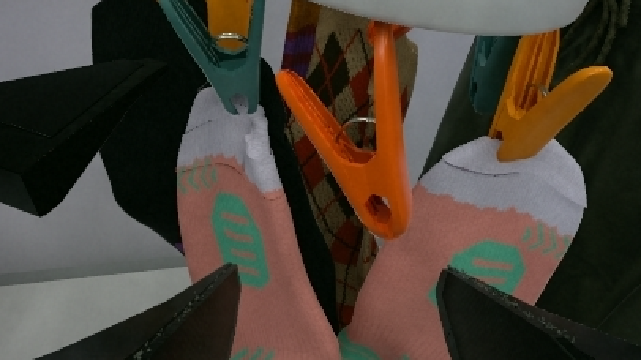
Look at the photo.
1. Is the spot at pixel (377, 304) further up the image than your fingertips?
no
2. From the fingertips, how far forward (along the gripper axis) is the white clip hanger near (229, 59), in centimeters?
8.0 cm
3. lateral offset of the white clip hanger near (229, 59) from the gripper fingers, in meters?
0.039 m to the left
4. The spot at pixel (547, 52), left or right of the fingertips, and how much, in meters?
0.080 m to the right
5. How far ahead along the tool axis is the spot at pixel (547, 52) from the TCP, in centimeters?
7.3 cm
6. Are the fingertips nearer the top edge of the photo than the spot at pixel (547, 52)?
no
